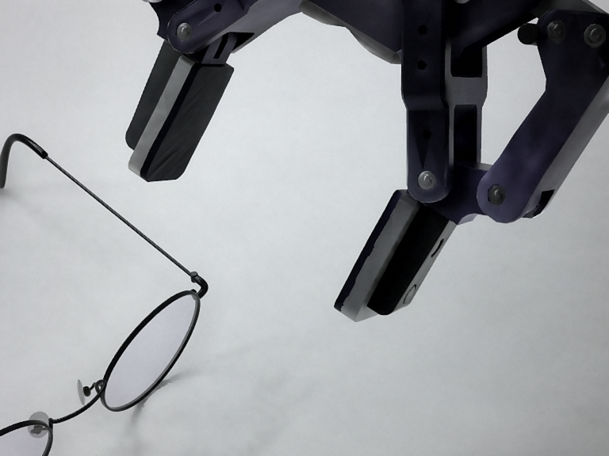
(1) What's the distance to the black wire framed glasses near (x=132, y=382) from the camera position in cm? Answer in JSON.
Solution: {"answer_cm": 50.4}
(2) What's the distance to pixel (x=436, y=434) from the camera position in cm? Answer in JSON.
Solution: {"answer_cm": 50.5}
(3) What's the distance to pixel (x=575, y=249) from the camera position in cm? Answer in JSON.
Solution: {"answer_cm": 56.4}
